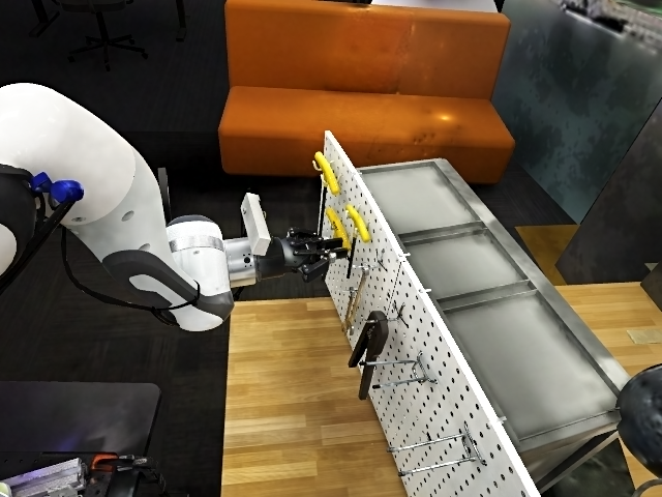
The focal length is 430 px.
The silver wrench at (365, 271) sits 766 mm from the camera.
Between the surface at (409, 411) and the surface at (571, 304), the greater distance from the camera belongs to the surface at (571, 304).
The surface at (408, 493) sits 814 mm from the camera.
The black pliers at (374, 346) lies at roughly 719 mm from the camera.
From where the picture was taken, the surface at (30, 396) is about 871 mm away.
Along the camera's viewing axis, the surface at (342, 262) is 1005 mm out.
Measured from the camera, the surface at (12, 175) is 316 mm away.
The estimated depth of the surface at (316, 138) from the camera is 2379 mm.
